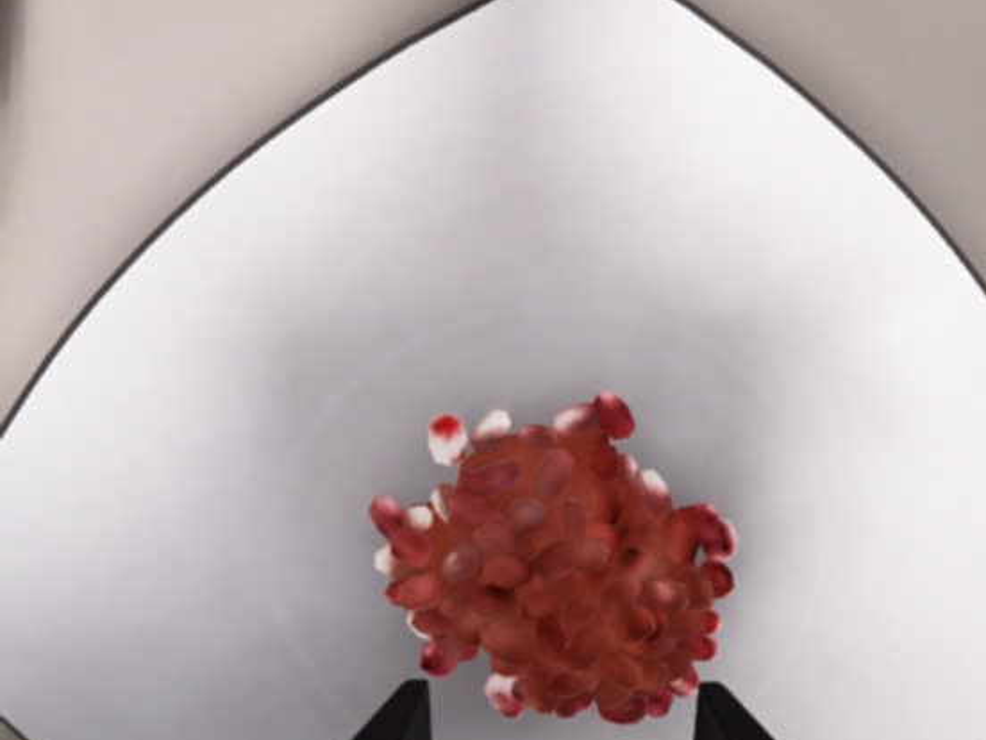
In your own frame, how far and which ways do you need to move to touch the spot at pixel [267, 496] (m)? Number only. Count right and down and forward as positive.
-0.056, -0.007, +0.046
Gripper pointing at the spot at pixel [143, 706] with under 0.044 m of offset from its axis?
no
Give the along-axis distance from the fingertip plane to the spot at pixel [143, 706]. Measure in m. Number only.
0.037
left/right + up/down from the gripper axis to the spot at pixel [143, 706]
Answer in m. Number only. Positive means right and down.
-0.081, +0.034
